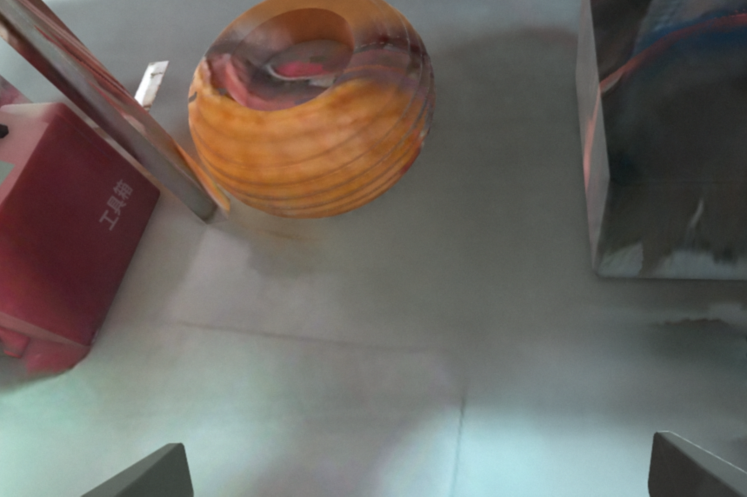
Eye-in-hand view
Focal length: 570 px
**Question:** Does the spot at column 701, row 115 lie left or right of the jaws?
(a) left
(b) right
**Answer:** b

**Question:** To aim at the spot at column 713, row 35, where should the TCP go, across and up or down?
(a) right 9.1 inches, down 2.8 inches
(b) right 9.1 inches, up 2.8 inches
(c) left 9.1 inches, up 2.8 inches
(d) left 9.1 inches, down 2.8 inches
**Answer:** b

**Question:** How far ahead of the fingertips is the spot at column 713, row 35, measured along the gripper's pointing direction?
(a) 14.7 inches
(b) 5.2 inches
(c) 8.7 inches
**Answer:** a

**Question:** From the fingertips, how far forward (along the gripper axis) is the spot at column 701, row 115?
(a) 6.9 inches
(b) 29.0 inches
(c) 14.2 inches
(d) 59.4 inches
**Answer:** c

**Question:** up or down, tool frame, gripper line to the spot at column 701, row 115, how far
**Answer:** Up 0.5 inches

